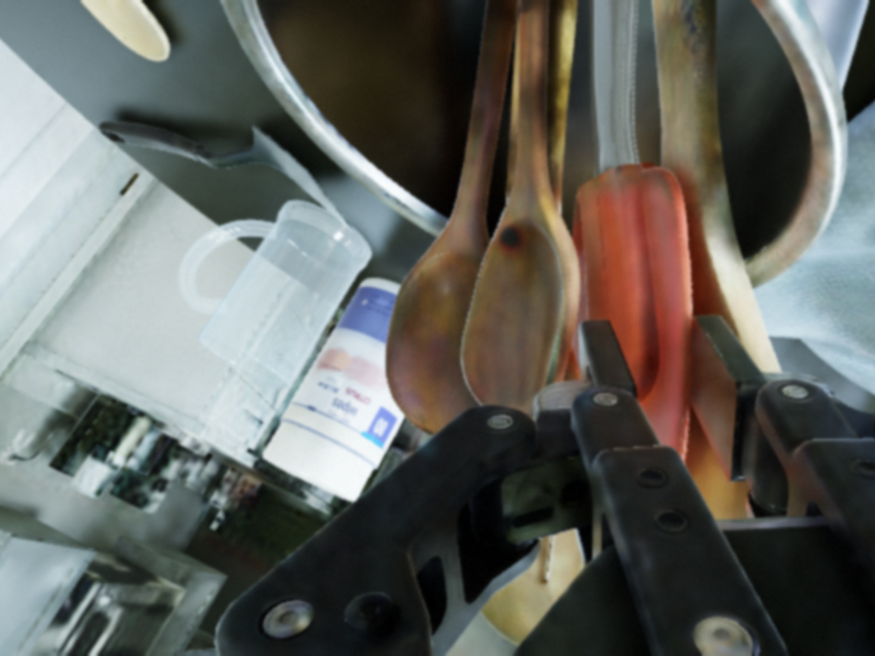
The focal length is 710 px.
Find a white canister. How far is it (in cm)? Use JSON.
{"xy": [337, 474], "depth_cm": 67.6}
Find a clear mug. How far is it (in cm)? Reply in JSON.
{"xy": [307, 240], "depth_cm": 63.8}
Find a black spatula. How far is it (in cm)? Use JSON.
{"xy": [142, 137], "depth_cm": 64.9}
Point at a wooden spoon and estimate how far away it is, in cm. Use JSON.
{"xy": [526, 319], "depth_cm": 20.4}
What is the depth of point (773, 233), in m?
0.165
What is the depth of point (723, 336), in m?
0.151
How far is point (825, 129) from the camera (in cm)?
12.1
